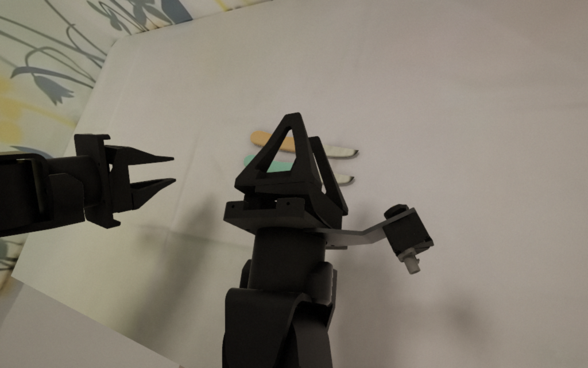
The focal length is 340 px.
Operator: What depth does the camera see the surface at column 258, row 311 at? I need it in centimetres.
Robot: 22.4 cm
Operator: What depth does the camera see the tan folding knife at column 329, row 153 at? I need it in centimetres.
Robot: 44.6 cm
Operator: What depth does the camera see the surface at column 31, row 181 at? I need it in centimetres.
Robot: 32.6 cm
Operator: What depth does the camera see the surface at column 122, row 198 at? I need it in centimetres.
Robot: 37.9 cm
